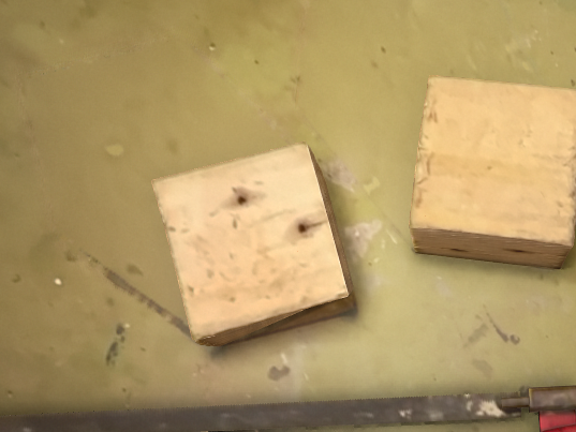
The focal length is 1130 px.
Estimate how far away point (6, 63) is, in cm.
66.4
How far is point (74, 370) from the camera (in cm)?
61.6
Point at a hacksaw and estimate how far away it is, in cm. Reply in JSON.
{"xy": [507, 405], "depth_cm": 58.2}
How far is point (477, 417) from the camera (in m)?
0.58
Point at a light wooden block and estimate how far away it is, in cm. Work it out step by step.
Location: (269, 262)
Endpoints: (233, 159), (275, 322)
Size in the image = sqrt((275 - 233)^2 + (322 - 159)^2) = 168 px
True size: about 8.3 cm
Distance = focal length * true size / size in the image = 1130 * 8.3 / 168 = 55.8 cm
